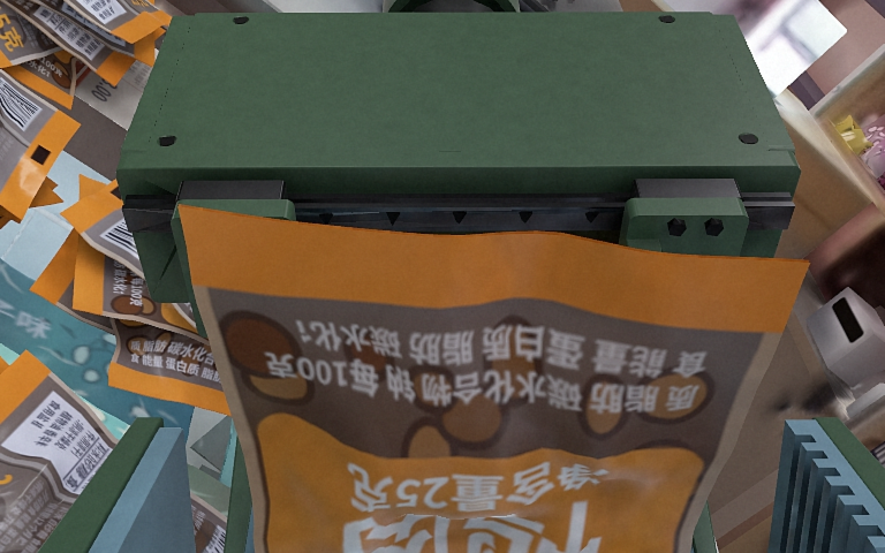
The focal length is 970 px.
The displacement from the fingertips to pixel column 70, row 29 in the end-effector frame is eighteen centimetres left, three centimetres up and thirty-five centimetres forward.
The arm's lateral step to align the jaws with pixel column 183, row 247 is six centimetres left.
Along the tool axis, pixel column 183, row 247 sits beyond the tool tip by nine centimetres.
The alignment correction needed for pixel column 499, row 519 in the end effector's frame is zero centimetres right and one centimetre down.
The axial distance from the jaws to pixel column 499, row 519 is one centimetre.
